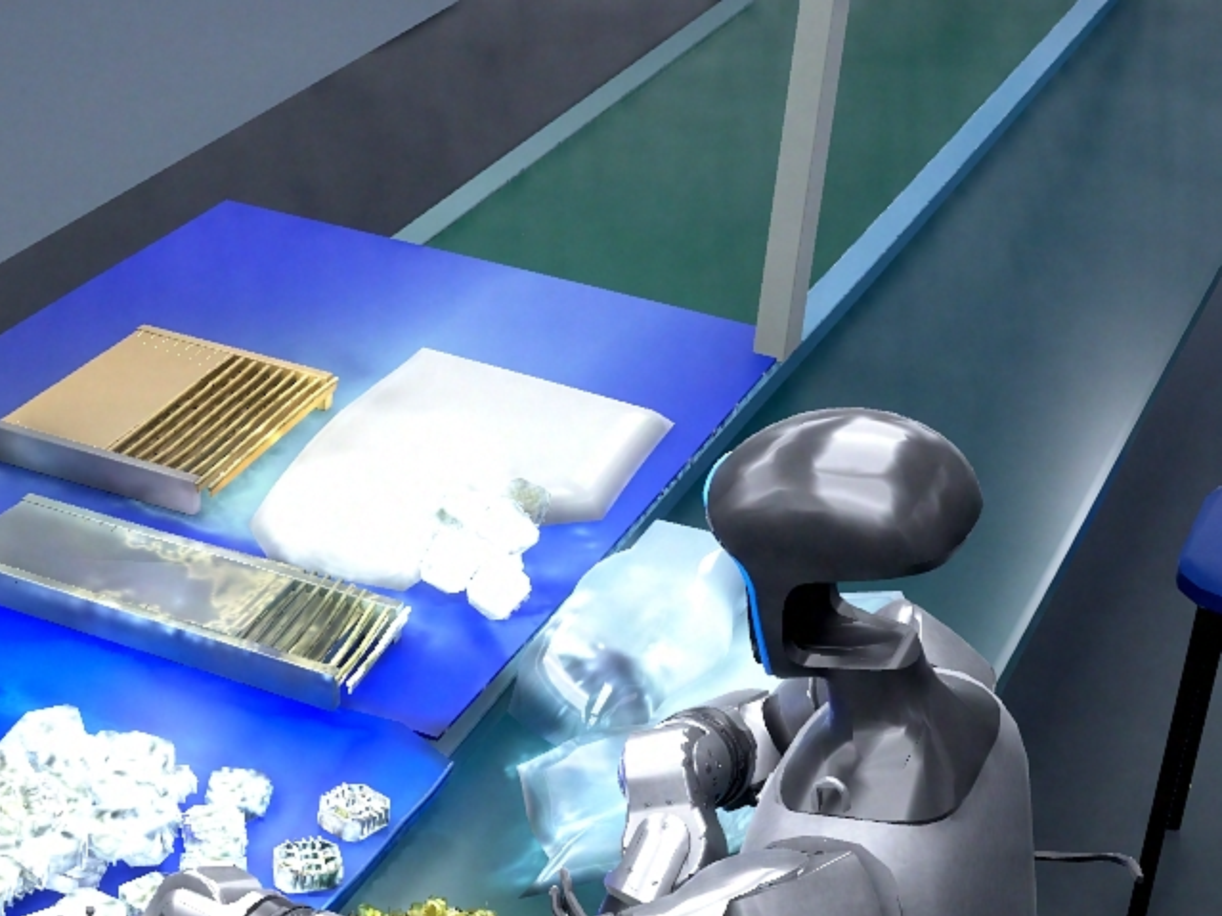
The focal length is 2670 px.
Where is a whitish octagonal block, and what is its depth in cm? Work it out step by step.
Position in the image: (249, 794)
Edges: (210, 778), (269, 802)
Size in the image = √((269 − 210)² + (802 − 778)²) = 64 px
Actual size ≈ 4.6 cm
Distance = focal length × actual size / size in the image = 2670 × 4.6 / 64 = 191.9 cm
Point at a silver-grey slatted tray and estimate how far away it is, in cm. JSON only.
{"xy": [226, 628], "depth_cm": 208.9}
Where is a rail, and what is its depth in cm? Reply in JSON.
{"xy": [823, 301], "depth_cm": 288.6}
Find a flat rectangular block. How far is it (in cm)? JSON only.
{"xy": [113, 435], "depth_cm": 237.2}
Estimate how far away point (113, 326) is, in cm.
266.7
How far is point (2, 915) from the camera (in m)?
1.750
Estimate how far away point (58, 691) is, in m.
2.047
